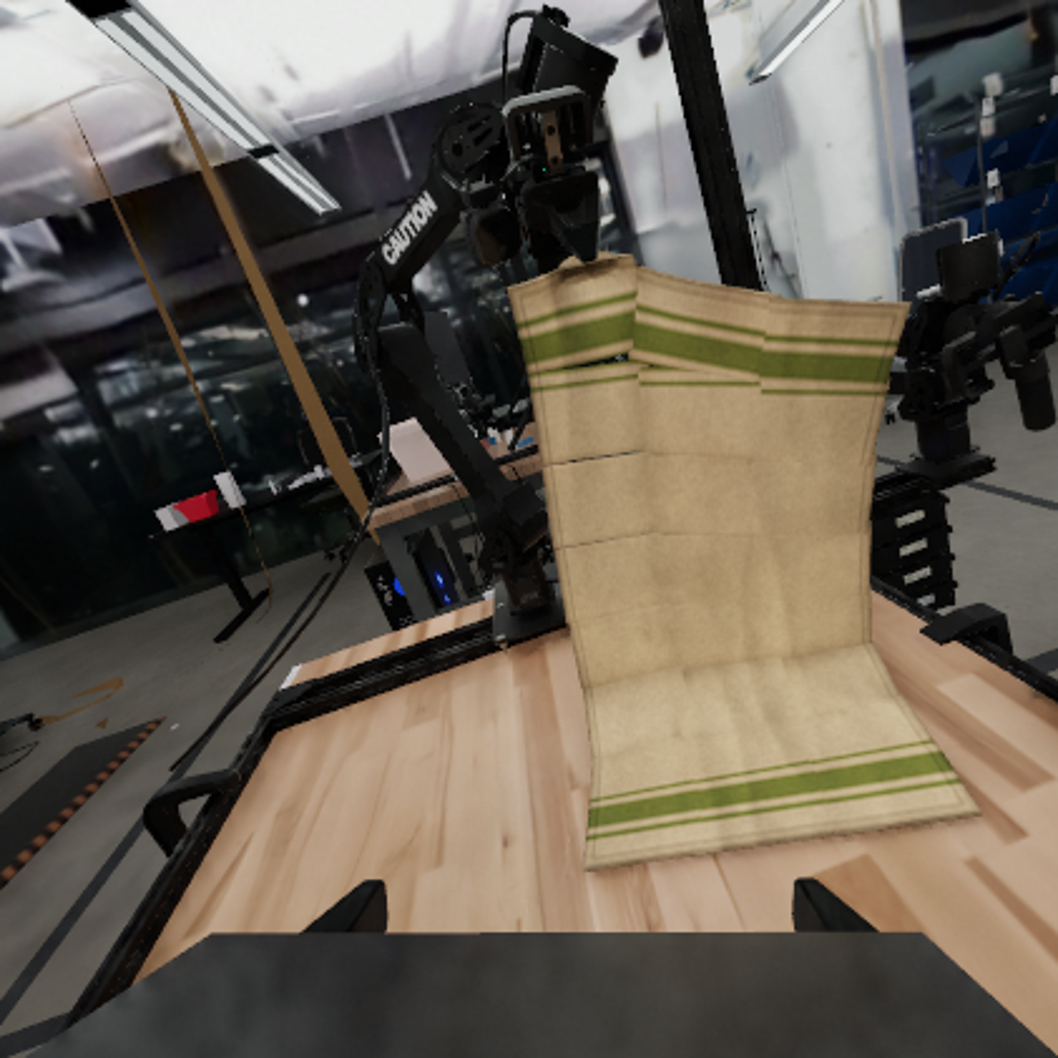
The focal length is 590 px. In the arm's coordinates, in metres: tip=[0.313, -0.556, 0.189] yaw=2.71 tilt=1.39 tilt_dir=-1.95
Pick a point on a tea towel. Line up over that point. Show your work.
Tea towel: pixel (745, 458)
Going straight down, the gripper lands: below the image
Error right in the image ~ 0.119 m
Error up in the image ~ 0.373 m
Image right, in the arm's axes = (cos(yaw), sin(yaw)) = (cos(2.71), sin(2.71)) = (-0.908, 0.418)
Image up, in the arm's axes = (-sin(yaw), cos(yaw)) = (-0.418, -0.908)
Move = error right * image right + error up * image up = 0.119 * (-0.908, 0.418) + 0.373 * (-0.418, -0.908) = (-0.264, -0.289) m
Goal = tip + move = (0.313, -0.556) + (-0.264, -0.289) = (0.049, -0.845) m
Length of the move = sqrt((-0.264)**2 + (-0.289)**2) = 0.391 m
Already lined up (within 0.02 m)? 0.391 >= 0.02, so no
